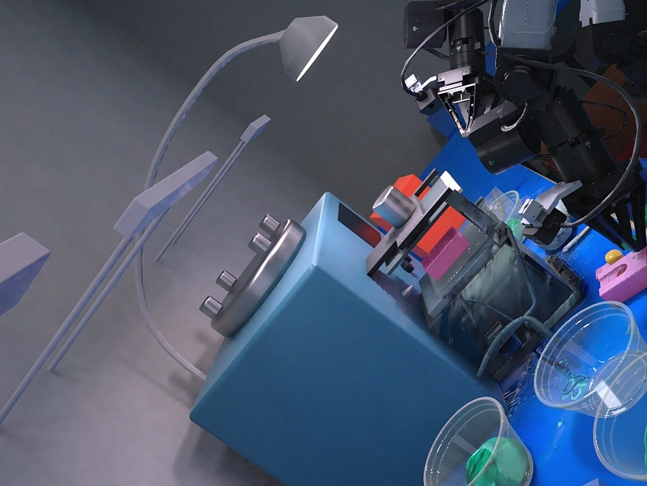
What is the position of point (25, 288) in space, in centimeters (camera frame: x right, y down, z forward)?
(-15.0, 2.3, 32.2)

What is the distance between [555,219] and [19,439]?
2.173 ft

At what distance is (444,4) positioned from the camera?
101.7 centimetres

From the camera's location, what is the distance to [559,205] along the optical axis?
102.1 cm

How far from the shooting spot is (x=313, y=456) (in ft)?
2.863

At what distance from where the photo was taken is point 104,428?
843mm

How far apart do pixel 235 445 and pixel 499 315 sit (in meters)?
0.404

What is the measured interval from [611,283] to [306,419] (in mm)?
426

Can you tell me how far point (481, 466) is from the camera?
0.743 m

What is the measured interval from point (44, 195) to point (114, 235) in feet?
0.495

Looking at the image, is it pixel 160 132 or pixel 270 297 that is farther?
pixel 160 132

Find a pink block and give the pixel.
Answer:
[438, 263]

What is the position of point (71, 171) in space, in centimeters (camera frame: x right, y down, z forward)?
(-55.5, -15.8, 141.3)

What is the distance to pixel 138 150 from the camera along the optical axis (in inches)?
71.30

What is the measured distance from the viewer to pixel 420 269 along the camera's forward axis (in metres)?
1.212

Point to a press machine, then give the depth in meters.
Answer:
[496, 300], 0.881 meters

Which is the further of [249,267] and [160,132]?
[160,132]

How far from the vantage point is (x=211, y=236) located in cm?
165.0

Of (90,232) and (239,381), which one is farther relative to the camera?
(90,232)
